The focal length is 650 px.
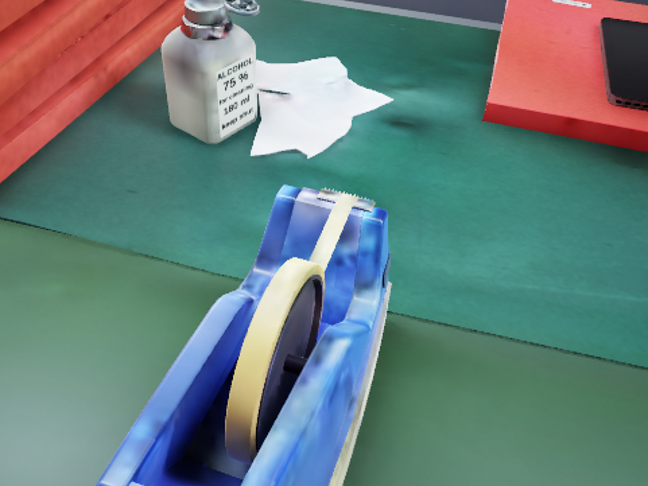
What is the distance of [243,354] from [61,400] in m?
0.16

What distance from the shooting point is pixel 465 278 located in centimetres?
43.1

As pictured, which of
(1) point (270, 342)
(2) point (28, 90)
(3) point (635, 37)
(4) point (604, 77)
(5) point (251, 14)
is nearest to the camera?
(1) point (270, 342)

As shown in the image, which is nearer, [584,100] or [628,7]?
[584,100]

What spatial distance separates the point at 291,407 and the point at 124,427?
12.7 centimetres

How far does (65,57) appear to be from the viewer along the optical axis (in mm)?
515

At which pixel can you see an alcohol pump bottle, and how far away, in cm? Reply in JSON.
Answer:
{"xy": [209, 82], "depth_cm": 48.8}

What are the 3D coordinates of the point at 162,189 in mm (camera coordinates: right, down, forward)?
(-120, -40, 483)

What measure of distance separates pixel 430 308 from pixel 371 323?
0.09 metres

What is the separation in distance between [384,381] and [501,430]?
0.07 m

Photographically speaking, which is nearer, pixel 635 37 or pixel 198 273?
pixel 198 273

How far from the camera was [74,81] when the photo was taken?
0.55 m

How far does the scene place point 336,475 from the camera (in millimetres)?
292

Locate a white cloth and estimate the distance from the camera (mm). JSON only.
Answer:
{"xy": [311, 113], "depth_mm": 565}

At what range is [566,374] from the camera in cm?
38.0

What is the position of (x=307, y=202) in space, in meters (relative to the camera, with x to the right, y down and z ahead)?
(-0.008, -0.021, 0.341)

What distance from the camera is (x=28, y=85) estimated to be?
482 millimetres

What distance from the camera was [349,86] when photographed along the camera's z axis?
23.44 inches

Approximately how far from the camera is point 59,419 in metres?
0.34
